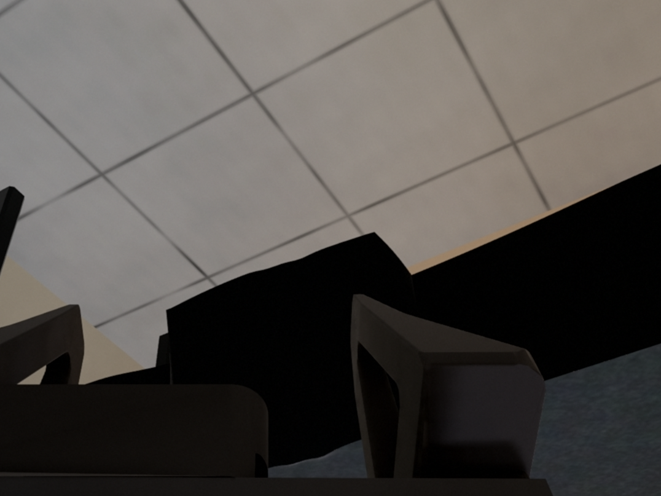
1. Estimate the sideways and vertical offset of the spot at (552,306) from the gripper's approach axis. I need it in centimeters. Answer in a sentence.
The in-plane displacement from the gripper axis to the spot at (552,306) amounts to 20.7 centimetres to the right and 16.4 centimetres down.
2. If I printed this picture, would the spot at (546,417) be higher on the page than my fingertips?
No.
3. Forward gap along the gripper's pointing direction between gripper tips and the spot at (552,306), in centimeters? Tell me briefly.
Approx. 29.7 centimetres.
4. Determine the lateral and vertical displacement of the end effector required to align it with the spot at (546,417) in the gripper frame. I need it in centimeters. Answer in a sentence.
Shift 20.1 centimetres to the right and 22.8 centimetres down.
